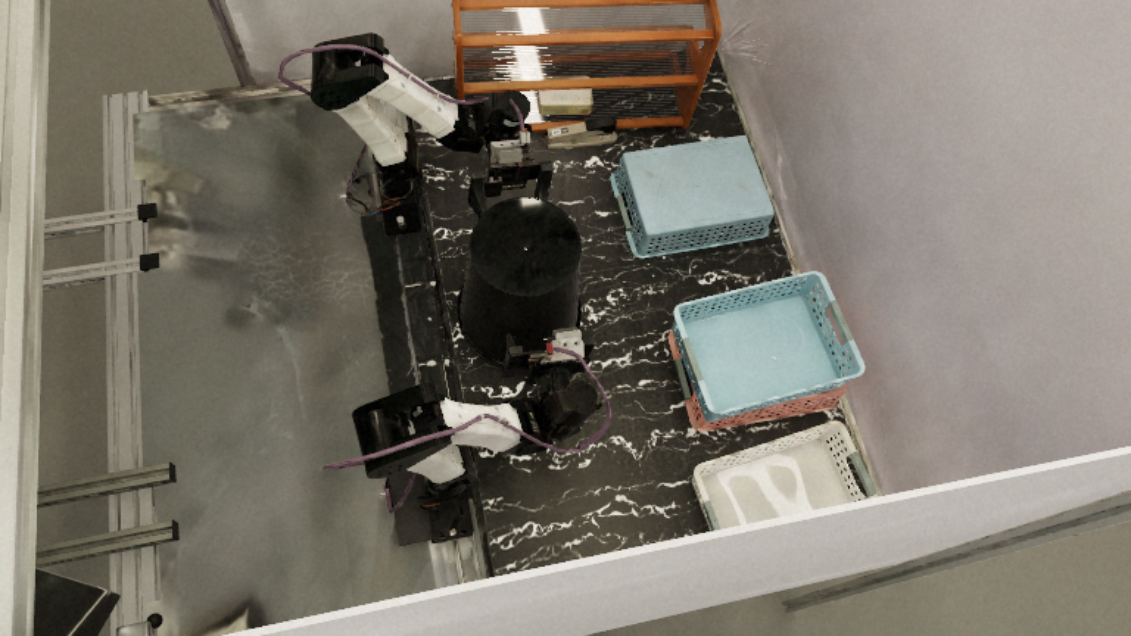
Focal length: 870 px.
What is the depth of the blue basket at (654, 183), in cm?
174.0
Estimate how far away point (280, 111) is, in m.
1.816
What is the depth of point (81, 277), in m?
1.630
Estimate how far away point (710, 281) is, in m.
1.744
